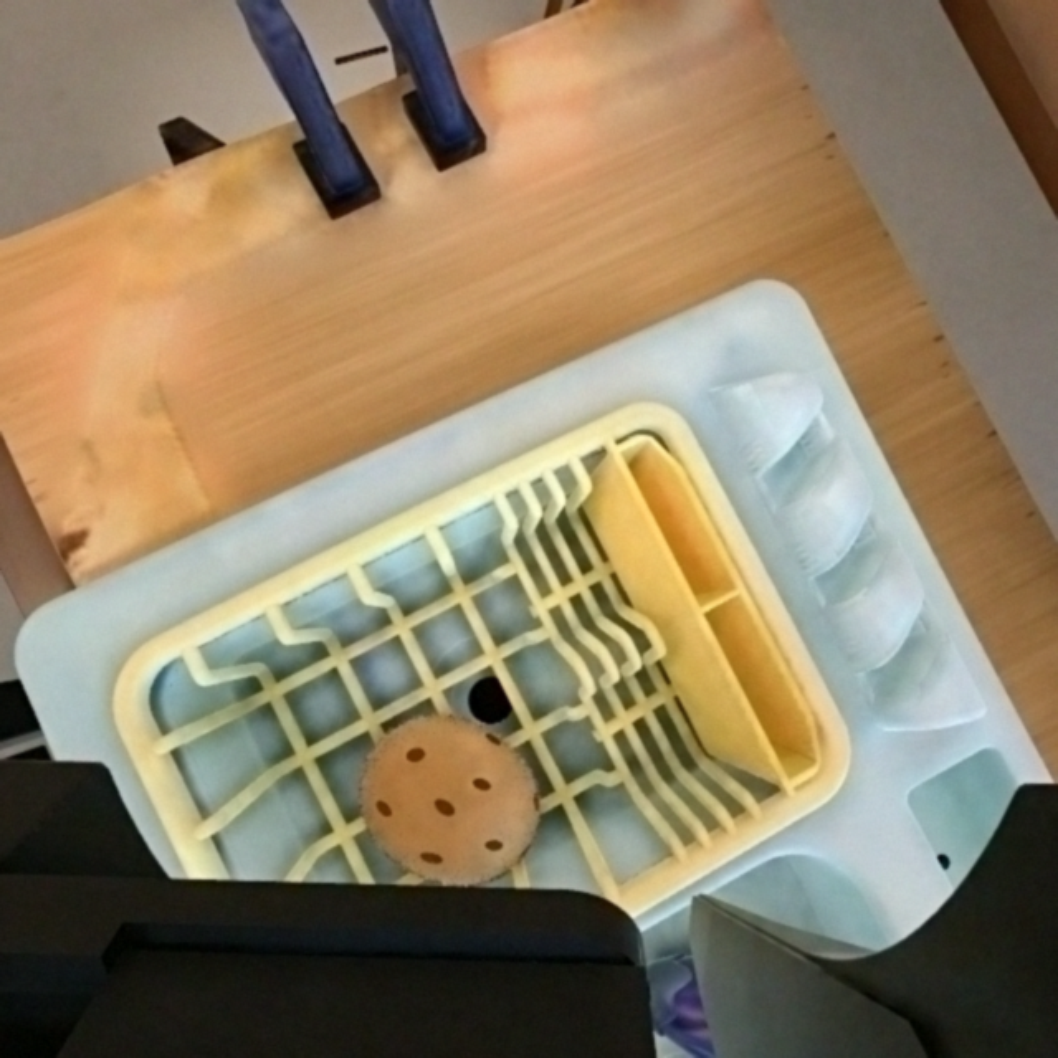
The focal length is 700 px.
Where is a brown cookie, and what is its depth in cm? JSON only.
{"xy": [438, 776], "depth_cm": 21.4}
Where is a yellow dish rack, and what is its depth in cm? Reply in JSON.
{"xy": [642, 521], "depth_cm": 20.9}
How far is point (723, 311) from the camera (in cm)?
22.1
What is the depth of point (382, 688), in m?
0.255
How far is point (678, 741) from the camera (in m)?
0.260
